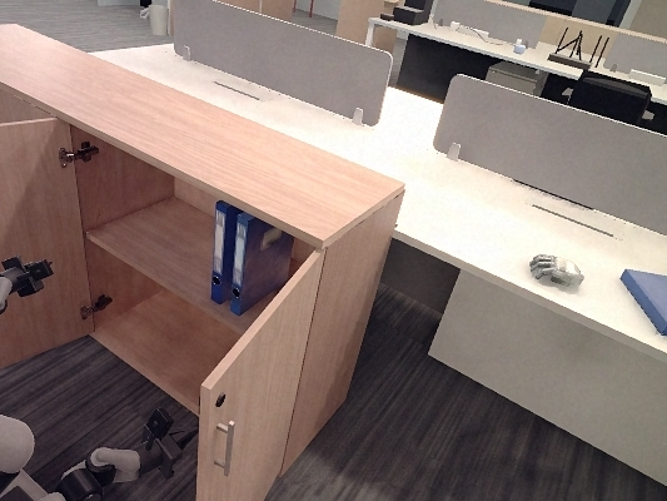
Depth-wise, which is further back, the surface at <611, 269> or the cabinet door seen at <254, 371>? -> surface at <611, 269>
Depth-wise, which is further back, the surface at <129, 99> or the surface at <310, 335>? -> surface at <129, 99>
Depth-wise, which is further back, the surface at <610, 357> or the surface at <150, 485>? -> surface at <610, 357>
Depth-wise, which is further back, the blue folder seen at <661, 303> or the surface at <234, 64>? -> surface at <234, 64>
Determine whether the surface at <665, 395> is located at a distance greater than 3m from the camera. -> no
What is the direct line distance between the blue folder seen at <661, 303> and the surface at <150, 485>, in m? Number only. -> 1.47
